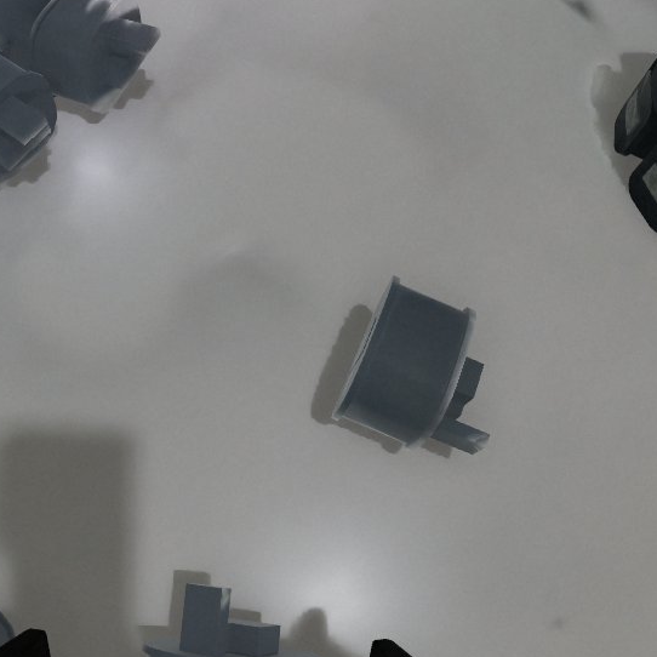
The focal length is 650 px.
point (13,60) depth (from camera) ... 0.166 meters
further back: point (378,333) or point (13,30) ... Point (13,30)
camera distance difference point (44,104) vs point (370,378) ... 0.028 meters
point (635,181) distance to camera ... 0.184 meters
